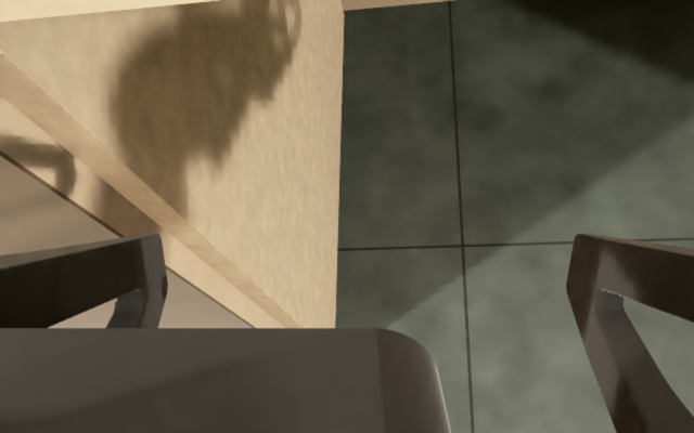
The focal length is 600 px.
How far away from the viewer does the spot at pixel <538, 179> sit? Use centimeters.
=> 87.0
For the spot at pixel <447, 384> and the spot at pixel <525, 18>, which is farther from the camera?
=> spot at pixel <525, 18>
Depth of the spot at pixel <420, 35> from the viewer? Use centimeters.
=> 99.8
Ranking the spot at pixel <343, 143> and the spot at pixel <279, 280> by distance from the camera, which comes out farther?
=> spot at pixel <343, 143>
